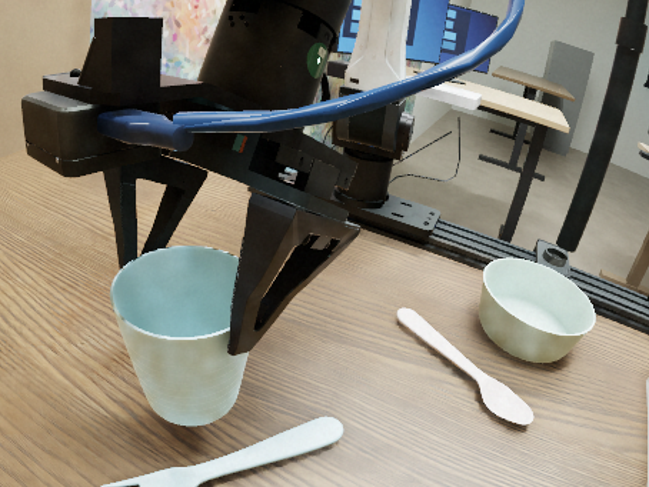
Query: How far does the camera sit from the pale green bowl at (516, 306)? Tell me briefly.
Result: Estimated at 17.4 inches.
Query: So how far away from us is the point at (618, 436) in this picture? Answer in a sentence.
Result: Its depth is about 11.9 inches.
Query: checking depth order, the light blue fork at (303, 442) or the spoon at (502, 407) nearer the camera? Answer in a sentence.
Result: It looks like the light blue fork is nearer.
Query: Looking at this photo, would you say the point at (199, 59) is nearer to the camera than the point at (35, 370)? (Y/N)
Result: N
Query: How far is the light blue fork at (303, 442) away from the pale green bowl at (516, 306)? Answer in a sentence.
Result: That's roughly 11.2 inches.
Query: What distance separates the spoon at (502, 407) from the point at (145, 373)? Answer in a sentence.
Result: It's about 10.4 inches.
